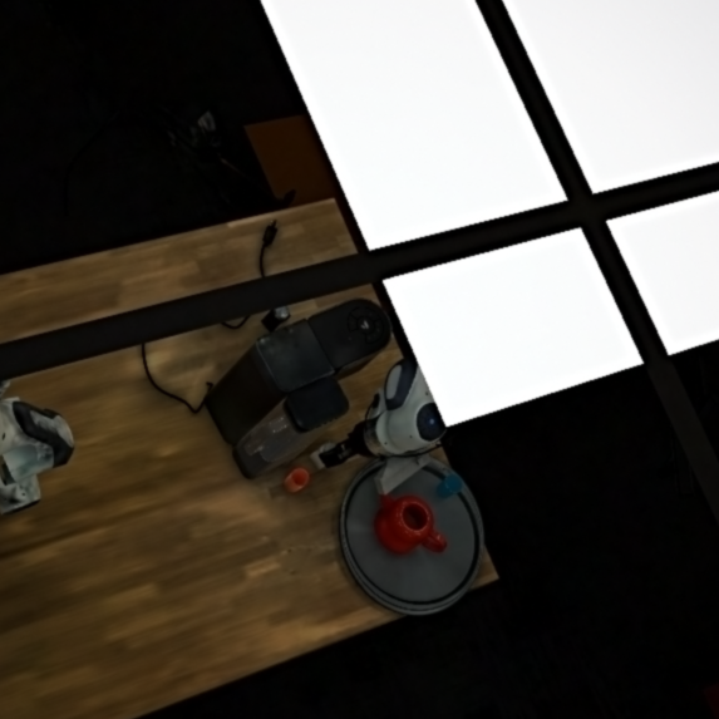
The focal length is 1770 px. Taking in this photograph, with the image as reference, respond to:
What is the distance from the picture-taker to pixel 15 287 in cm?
350.9

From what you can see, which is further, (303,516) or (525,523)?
(525,523)

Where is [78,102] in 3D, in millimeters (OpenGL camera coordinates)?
(-730, 668, -4590)

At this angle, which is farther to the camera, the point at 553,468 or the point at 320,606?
the point at 553,468

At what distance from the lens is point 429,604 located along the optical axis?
11.843 feet

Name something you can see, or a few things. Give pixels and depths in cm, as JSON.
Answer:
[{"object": "water tank lid", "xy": [314, 414], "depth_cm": 332.0}, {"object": "transparent container", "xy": [282, 447], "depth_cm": 338.8}, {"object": "dark coffee maker", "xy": [256, 390], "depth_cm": 338.2}]

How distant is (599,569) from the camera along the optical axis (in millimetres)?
4707

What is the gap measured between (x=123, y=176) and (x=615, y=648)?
1778 mm

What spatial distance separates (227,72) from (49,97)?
20.47 inches

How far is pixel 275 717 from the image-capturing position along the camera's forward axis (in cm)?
418.7

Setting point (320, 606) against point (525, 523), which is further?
point (525, 523)

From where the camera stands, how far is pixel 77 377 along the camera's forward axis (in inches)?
137.47

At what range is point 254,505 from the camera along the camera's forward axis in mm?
3544

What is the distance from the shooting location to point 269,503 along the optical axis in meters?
3.56

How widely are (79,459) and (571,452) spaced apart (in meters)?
1.78

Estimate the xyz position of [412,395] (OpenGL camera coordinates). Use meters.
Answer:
(0.099, -0.068, -3.307)

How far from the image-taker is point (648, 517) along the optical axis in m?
4.83

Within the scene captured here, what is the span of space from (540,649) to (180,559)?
1419 millimetres
